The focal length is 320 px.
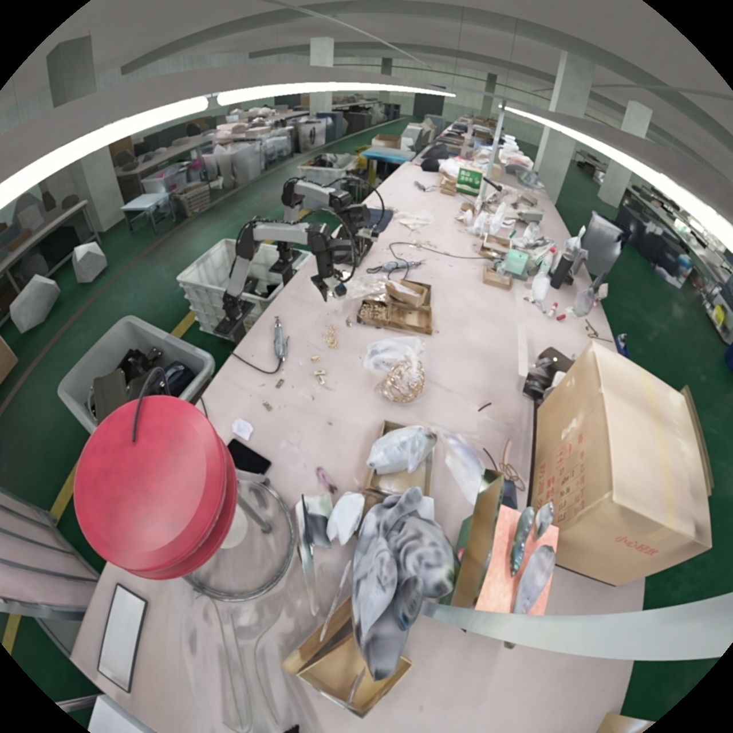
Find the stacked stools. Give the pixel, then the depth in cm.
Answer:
[150, 521], 32.5 cm

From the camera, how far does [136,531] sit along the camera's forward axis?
0.31 m

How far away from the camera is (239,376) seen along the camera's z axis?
1.07m

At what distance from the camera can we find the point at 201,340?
7.088ft

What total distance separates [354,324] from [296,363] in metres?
0.29

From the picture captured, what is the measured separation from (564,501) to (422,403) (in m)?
0.56

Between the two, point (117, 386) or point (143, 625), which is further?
point (117, 386)

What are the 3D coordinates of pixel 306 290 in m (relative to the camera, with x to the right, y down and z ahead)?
(-0.272, -0.345, 1.392)

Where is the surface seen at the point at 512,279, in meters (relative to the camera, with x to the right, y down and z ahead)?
(0.813, -0.485, 1.583)

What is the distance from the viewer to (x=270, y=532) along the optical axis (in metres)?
0.74

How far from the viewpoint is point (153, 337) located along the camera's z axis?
141.9cm

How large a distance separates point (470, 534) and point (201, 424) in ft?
1.85

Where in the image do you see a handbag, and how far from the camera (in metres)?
(109,402), 1.097 metres

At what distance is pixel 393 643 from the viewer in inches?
18.85

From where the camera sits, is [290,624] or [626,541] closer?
[626,541]

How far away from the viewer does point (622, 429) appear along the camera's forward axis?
1.807ft

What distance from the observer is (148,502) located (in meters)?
0.34

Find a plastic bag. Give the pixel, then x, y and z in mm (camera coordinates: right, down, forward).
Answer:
(387,450), at (55, 221, 812)

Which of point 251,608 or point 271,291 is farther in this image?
point 271,291

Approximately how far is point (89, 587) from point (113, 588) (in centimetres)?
61.8
